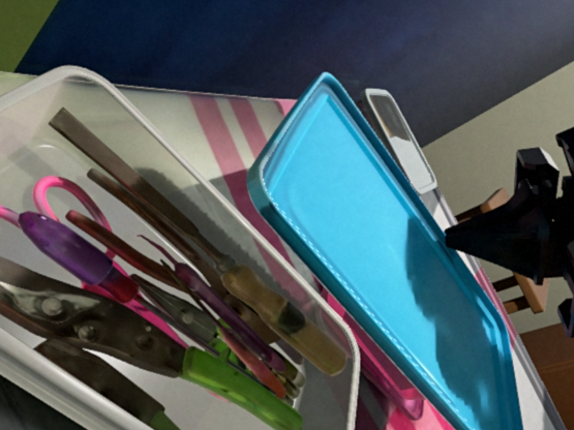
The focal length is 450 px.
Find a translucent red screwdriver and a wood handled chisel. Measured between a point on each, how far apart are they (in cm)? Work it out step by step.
Translucent red screwdriver: at (276, 385), depth ≈ 32.3 cm
Wood handled chisel: at (298, 330), depth ≈ 32.7 cm
Gap across the image ≈ 4.1 cm
Depth gap = 32.7 − 32.3 = 0.4 cm
Total distance = √(gap across the image² + depth gap²) = √(4.1² + 0.4²) = 4.1 cm
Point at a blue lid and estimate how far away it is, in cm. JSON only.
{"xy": [323, 158], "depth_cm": 27.7}
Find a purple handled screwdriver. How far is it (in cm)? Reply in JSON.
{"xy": [79, 250], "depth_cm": 24.3}
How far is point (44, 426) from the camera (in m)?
0.225
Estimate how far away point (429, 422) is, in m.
0.511
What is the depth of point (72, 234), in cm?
24.5
